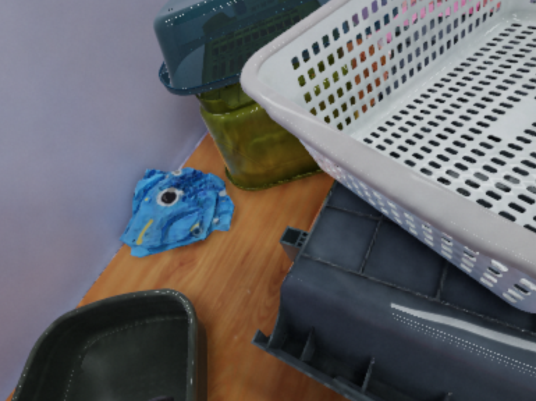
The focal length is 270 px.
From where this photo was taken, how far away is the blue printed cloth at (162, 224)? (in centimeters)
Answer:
About 49.8 cm.
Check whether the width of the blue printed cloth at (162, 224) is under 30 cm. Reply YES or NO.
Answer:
YES.
